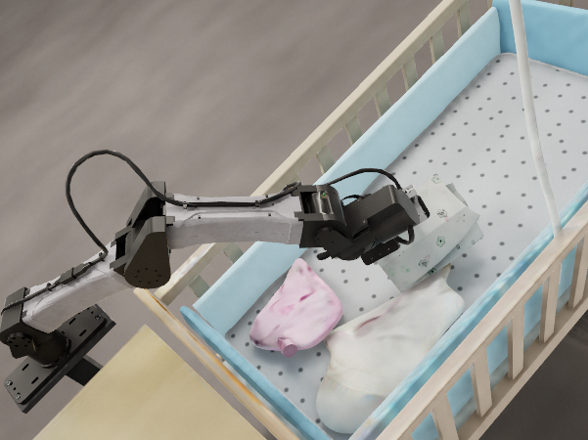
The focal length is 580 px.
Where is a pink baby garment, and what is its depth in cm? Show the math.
Pixel: (315, 303)
Endpoints: (276, 349), (323, 281)
Span in the image = sqrt((323 - 276)**2 + (349 - 281)**2) = 83 px
Physical span ~ 16.4 cm
Distance from the camera = focal length * physical span / span in the image = 580 * 16.4 / 83 = 114.6 cm
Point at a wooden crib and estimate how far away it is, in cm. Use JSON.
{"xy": [499, 385], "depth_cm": 107.5}
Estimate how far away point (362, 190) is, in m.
1.261
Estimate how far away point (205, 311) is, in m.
1.121
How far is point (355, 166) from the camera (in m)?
1.208
